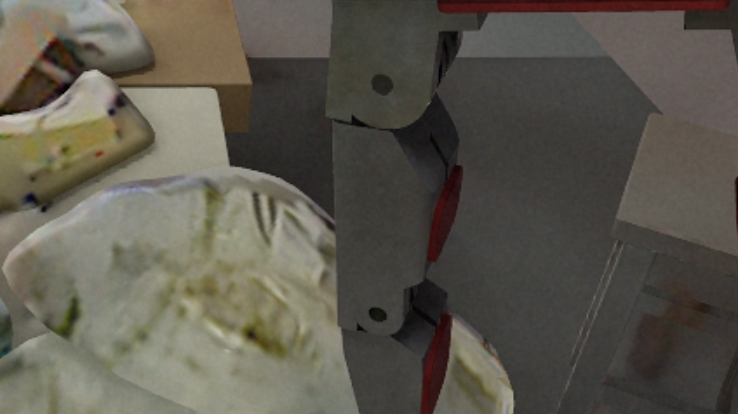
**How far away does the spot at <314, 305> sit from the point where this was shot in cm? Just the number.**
39.3

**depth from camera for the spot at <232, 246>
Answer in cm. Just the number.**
41.4

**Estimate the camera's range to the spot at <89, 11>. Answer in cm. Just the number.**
61.8

